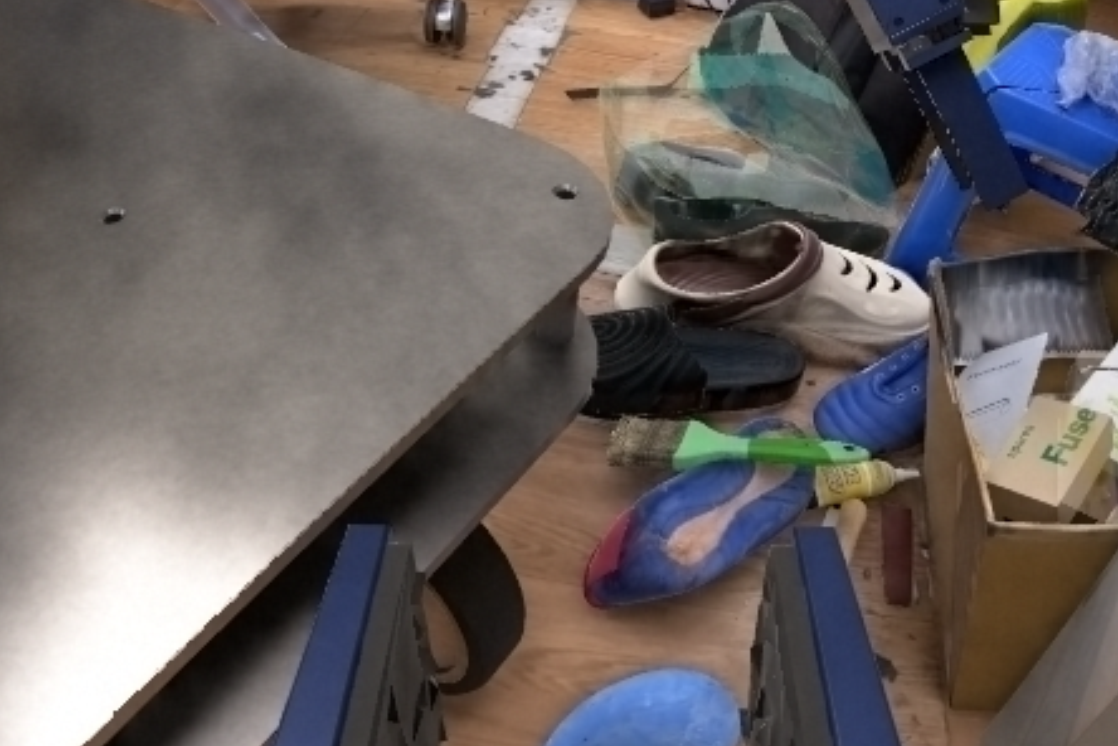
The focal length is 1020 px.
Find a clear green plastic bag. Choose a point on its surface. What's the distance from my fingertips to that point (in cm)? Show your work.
Where the fingertips would meet: pixel (592, 640), depth ≈ 9.2 cm
Clear green plastic bag: pixel (779, 122), depth ≈ 97.8 cm
Forward = object depth - fingertip depth = 97.8 - 9.2 = 88.6 cm
Right of the fingertips ≈ 16.4 cm
Down from the fingertips ≈ -24.8 cm
Total distance = √(forward² + right² + down²) = √(88.6² + 16.4² + (-24.8)²) = 93.5 cm
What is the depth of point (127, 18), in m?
0.57
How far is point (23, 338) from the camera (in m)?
0.35
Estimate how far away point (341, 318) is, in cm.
38.0
